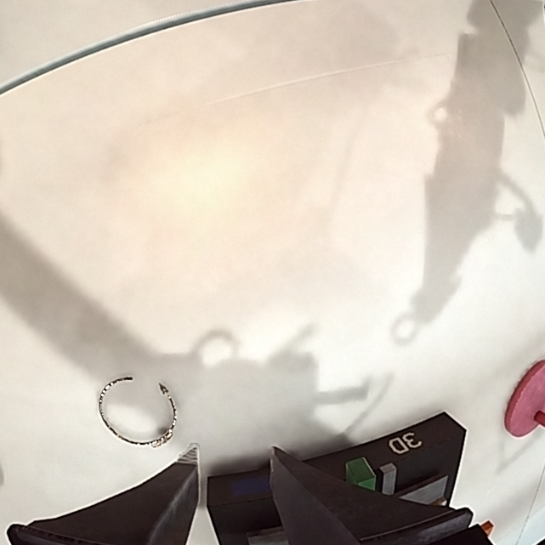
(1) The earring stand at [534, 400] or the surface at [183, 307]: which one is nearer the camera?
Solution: The surface at [183, 307]
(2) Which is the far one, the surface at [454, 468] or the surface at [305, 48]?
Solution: The surface at [454, 468]
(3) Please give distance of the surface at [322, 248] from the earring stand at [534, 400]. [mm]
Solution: 290 mm
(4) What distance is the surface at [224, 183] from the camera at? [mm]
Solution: 199 mm
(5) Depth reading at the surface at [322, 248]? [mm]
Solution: 215 mm
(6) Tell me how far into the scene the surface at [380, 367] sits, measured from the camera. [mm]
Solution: 237 mm
